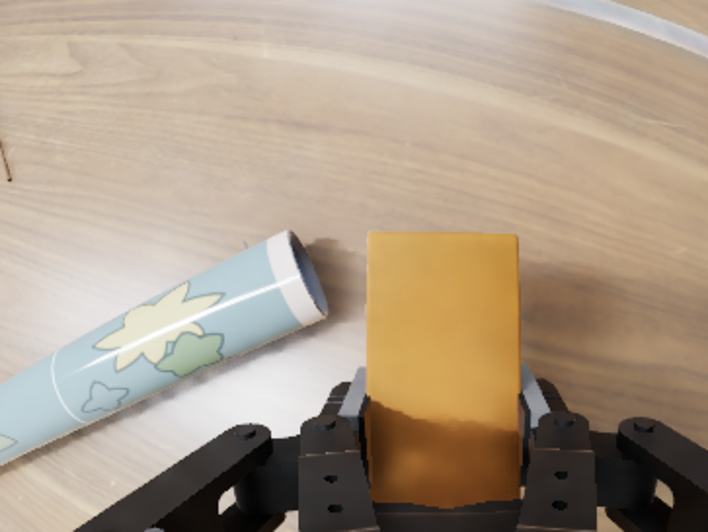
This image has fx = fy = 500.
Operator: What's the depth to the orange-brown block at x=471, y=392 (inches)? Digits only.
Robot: 4.9
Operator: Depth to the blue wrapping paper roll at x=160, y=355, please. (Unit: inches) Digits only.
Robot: 8.1
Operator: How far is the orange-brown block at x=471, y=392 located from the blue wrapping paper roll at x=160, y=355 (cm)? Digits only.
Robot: 14.3
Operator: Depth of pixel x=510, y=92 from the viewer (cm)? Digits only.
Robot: 24.0
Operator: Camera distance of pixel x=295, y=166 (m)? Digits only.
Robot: 0.251
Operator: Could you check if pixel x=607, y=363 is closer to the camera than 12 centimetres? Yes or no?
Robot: no
